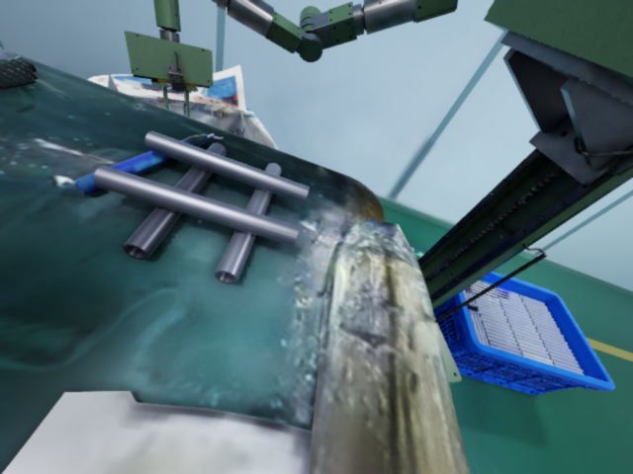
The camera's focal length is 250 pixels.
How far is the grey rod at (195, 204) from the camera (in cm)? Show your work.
True span ≈ 14.0 cm
Endpoints: (94, 174), (297, 235)
Span in pixels = √((297 - 94)² + (235 - 174)²) = 212 px
Depth = focal length · true span / span in pixels = 250 · 14.0 / 212 = 16.5 cm
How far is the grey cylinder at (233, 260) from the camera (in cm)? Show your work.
True span ≈ 4.0 cm
Endpoints: (223, 282), (247, 232)
Span in pixels = √((247 - 223)² + (282 - 232)²) = 55 px
Depth = focal length · true span / span in pixels = 250 · 4.0 / 55 = 18.2 cm
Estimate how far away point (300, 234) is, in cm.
22.7
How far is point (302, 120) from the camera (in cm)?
148.3
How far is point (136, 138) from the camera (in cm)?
24.0
